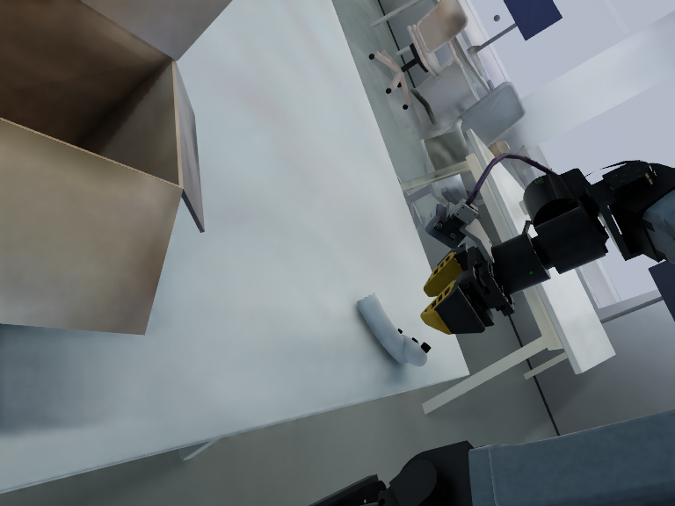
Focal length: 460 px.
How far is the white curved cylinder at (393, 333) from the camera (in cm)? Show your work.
True span ≈ 12.8 cm
Edges: (359, 300), (425, 364)
Apparent span = √((425 - 359)² + (364 - 300)²) = 92 px
Distance = focal length · true span / apparent span = 460 · 12.8 / 92 = 64.0 cm
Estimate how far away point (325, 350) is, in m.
0.533
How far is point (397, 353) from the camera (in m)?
0.634
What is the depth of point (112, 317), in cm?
24.2
